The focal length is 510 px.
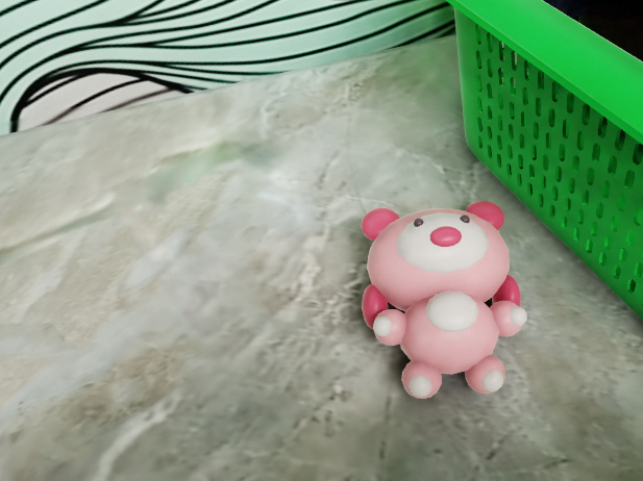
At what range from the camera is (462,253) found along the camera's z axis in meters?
0.17

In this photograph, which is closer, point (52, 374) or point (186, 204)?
point (52, 374)

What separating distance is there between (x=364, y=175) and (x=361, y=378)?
112 mm

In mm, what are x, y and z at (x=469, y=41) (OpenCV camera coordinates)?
(60, -80, 206)

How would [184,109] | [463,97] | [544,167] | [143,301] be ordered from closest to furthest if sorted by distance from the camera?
1. [544,167]
2. [143,301]
3. [463,97]
4. [184,109]

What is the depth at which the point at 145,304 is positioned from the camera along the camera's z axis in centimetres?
21.7

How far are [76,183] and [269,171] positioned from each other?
3.81 inches

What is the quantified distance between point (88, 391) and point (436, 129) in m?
0.21

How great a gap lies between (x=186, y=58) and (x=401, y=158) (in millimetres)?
164

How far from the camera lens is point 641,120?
0.12 m

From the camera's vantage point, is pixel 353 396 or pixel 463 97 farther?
pixel 463 97

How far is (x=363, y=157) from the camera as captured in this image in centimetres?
26.6

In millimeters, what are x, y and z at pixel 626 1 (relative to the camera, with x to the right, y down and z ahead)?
(130, -101, 212)

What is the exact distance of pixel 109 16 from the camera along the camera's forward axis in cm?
31.6

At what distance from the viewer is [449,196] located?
241 mm

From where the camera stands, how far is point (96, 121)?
31.0 centimetres

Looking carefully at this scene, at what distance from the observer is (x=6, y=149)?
0.30 m

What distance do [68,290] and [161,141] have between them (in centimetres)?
10.2

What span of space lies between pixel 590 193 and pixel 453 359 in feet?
0.26

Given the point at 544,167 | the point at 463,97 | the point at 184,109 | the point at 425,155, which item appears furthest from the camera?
the point at 184,109

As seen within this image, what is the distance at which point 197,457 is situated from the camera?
17.0 centimetres

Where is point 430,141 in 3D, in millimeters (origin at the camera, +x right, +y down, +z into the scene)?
(59, -52, 270)

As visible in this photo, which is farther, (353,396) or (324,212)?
(324,212)
